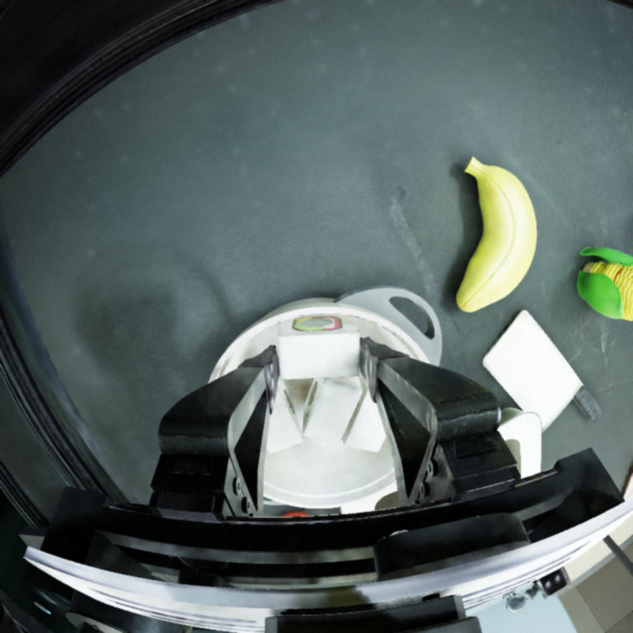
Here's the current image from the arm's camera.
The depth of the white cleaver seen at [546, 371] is 8.1 inches.
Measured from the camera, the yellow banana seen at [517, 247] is 6.1 inches away.
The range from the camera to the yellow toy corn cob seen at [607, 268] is 6.4 inches.
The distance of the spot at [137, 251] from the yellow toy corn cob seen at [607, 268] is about 12.6 inches.
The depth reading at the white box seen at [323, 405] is 6.5 inches.
